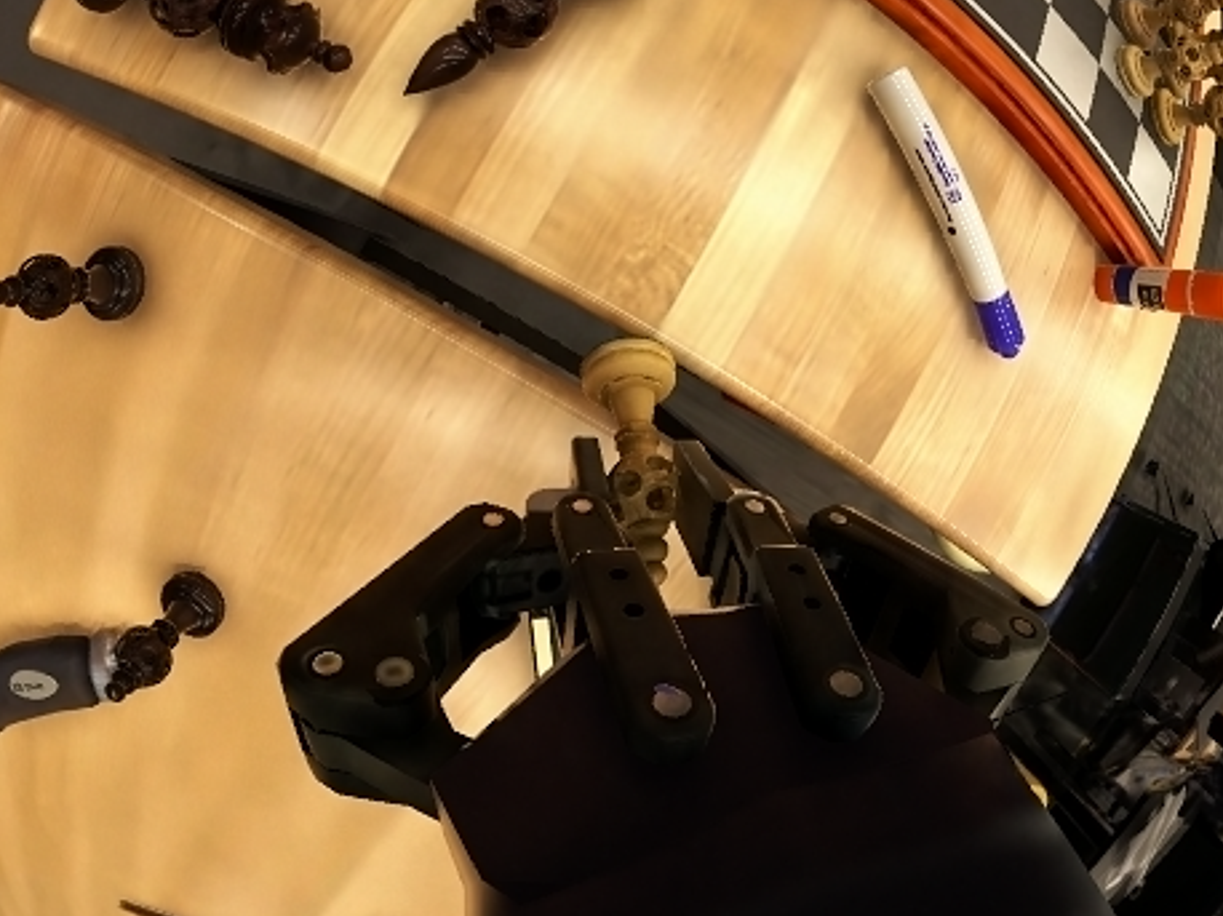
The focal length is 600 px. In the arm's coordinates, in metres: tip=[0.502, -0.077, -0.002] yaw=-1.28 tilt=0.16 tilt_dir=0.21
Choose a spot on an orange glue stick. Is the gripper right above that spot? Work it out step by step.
Orange glue stick: pixel (1109, 289)
Going straight down, the gripper lands at: (613, 435)
Error right in the image ≈ 0.244 m
Error up in the image ≈ 0.078 m
Image right, in the arm's axes = (cos(yaw), sin(yaw)) = (cos(-1.28), sin(-1.28)) = (0.287, -0.958)
Image up, in the arm's axes = (-sin(yaw), cos(yaw)) = (0.958, 0.287)
Move = error right × image right + error up × image up = 0.244 × (0.287, -0.958) + 0.078 × (0.958, 0.287) = (0.145, -0.211) m
Target = tip + move = (0.502, -0.077) + (0.145, -0.211) = (0.647, -0.288) m
Length of the move = √(0.145² + (-0.211)²) = 0.256 m
Lined up (within 0.02 m)? 0.256 ≥ 0.02, so no
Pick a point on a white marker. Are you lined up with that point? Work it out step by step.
White marker: pixel (911, 121)
Going straight down, the gripper lands at: (613, 435)
Error right in the image ≈ 0.104 m
Error up in the image ≈ 0.121 m
Image right, in the arm's axes = (cos(yaw), sin(yaw)) = (cos(-1.28), sin(-1.28)) = (0.287, -0.958)
Image up, in the arm's axes = (-sin(yaw), cos(yaw)) = (0.958, 0.287)
Move = error right × image right + error up × image up = 0.104 × (0.287, -0.958) + 0.121 × (0.958, 0.287) = (0.146, -0.065) m
Target = tip + move = (0.502, -0.077) + (0.146, -0.065) = (0.648, -0.142) m
Length of the move = √(0.146² + (-0.065)²) = 0.160 m
Lined up (within 0.02 m)? 0.160 ≥ 0.02, so no
